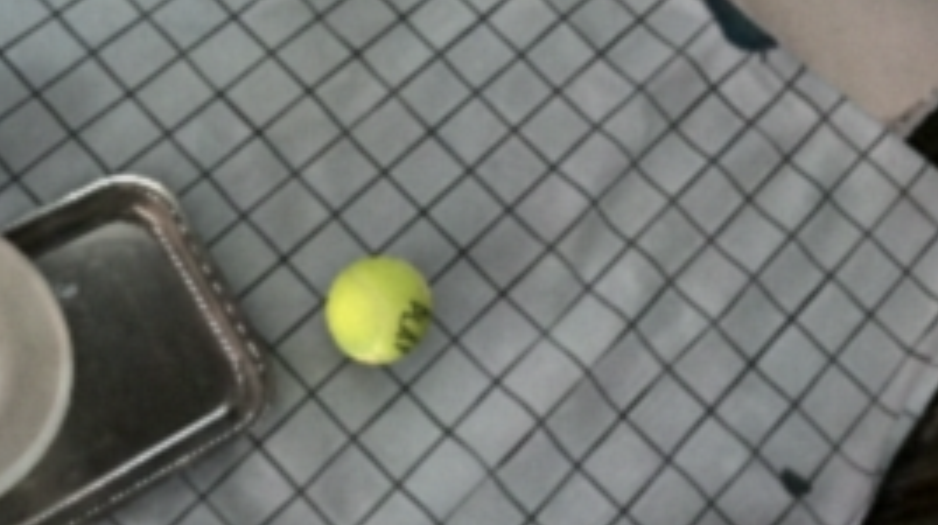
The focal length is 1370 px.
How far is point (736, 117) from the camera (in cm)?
101.4
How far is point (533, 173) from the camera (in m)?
0.963
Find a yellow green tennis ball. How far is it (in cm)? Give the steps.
Position in the image: (383, 292)
Edge pixels: (341, 346), (416, 271)
Apparent size = sqrt((416 - 341)^2 + (346 - 271)^2) = 106 px
Physical size: about 6.6 cm
Distance = focal length * physical size / apparent size = 1370 * 6.6 / 106 = 85.3 cm
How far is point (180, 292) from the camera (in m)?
0.874
